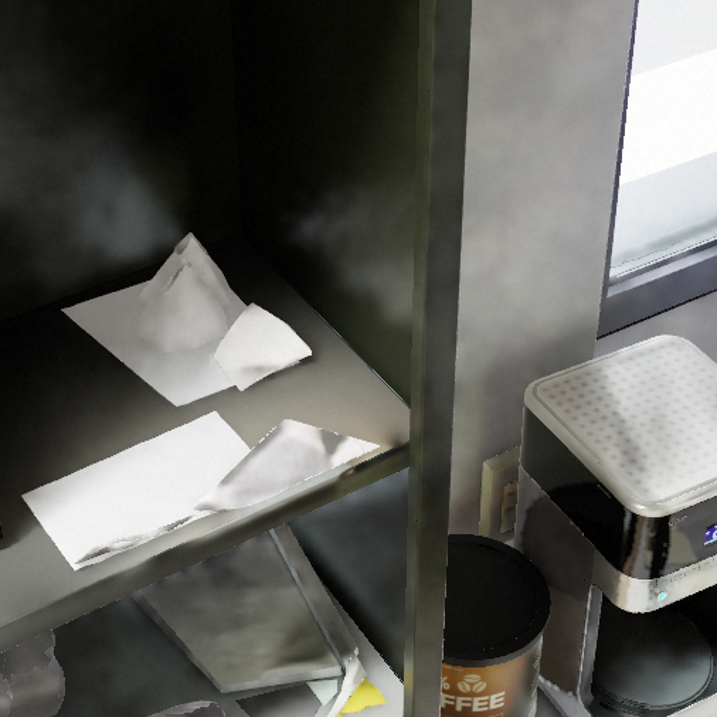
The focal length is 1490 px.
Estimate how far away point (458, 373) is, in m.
1.530
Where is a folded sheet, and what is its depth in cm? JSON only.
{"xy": [82, 503], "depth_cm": 102.8}
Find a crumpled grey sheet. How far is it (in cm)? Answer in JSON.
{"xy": [174, 328], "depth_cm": 115.4}
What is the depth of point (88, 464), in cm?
106.2
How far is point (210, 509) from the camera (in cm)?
101.1
